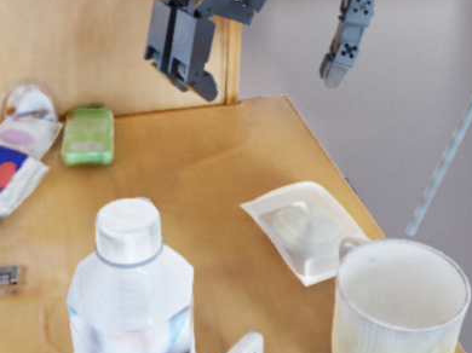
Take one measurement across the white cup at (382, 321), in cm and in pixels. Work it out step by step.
Real size ≈ 8.1 cm
Opposite edges: (334, 317), (459, 329)
Apparent size = √((459 - 334)² + (329 - 317)²) = 126 px
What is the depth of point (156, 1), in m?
0.605
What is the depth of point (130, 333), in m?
0.358
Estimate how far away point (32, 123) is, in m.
0.770
